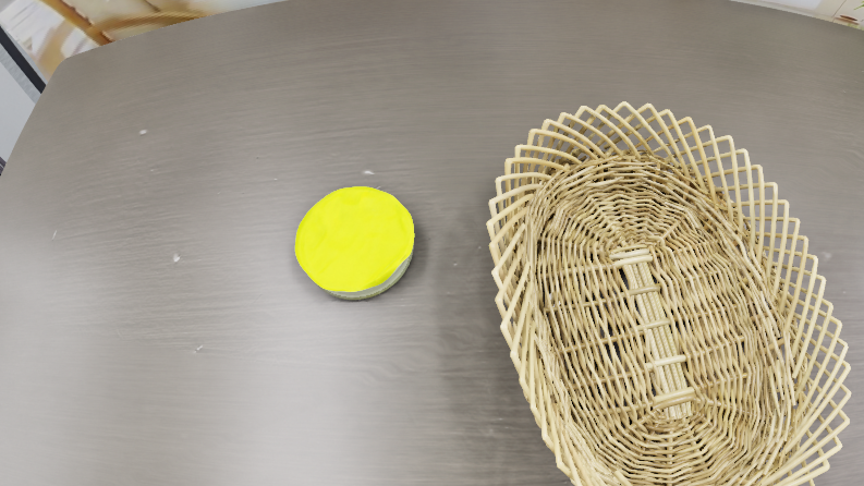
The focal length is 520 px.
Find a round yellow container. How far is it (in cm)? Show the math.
Location: (364, 244)
Edges: (312, 282), (399, 203)
Apparent size = sqrt((399 - 312)^2 + (282 - 203)^2) = 118 px
True size ≈ 8.9 cm
Depth = focal length * true size / apparent size = 520 * 8.9 / 118 = 39.2 cm
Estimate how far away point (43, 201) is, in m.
0.425
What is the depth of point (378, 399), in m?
0.353
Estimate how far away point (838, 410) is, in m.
0.276
